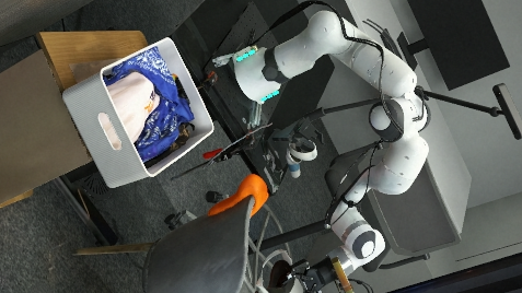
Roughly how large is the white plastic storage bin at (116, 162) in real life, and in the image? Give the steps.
Physical span: about 29.8 cm
Opposite edges: (114, 62), (166, 167)
Apparent span = sqrt((166 - 114)^2 + (167 - 62)^2) = 117 px
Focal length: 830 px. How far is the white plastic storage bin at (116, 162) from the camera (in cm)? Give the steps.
Distance = focal length * physical span / apparent span = 830 * 29.8 / 117 = 211.4 cm
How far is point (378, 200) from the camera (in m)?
3.472
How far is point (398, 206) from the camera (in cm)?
341.7
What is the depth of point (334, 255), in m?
2.568
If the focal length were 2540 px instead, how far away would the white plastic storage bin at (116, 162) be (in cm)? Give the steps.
Distance = focal length * physical span / apparent span = 2540 * 29.8 / 117 = 646.9 cm
